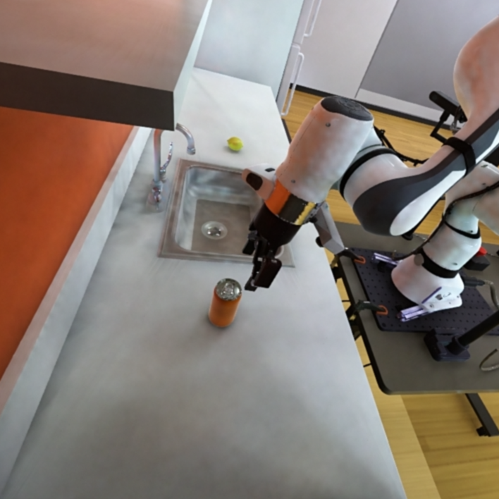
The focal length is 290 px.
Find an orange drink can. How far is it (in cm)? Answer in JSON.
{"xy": [229, 304], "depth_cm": 56.3}
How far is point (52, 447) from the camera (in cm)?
41.9
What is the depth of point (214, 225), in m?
1.019
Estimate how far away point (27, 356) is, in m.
0.404
